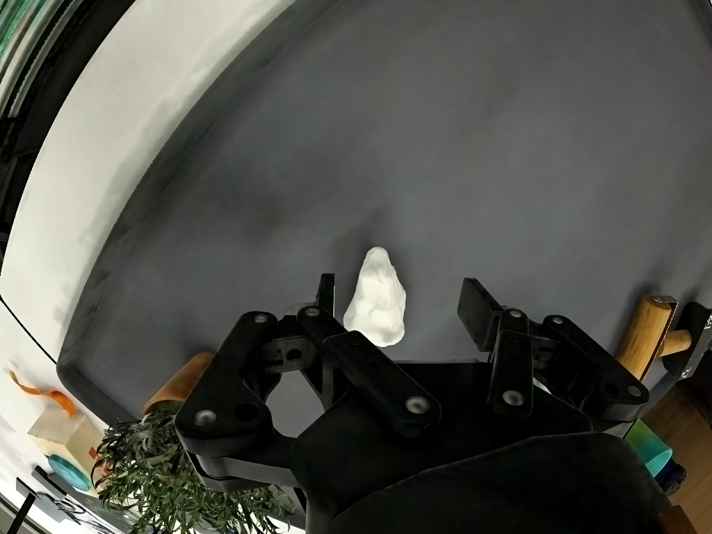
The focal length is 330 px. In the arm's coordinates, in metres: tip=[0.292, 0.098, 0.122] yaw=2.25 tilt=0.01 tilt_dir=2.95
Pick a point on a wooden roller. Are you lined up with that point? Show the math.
Wooden roller: at (694, 330)
Where the gripper would land: (388, 263)
Offset right in the picture ≈ 0.408 m
Offset up in the picture ≈ -0.069 m
Picture right, in the arm's axes = (cos(yaw), sin(yaw)) = (cos(2.25), sin(2.25)) = (-0.628, 0.778)
Picture up, in the arm's axes = (-sin(yaw), cos(yaw)) = (-0.778, -0.628)
Move = offset right × picture right + offset up × picture up = 0.408 × (-0.628, 0.778) + (-0.069) × (-0.778, -0.628) = (-0.203, 0.361) m
New position = tip + move = (0.292, 0.098) + (-0.203, 0.361) = (0.089, 0.459) m
Distance to move = √((-0.203)² + 0.361²) = 0.414 m
Lined up (within 0.02 m)? 0.414 ≥ 0.02, so no
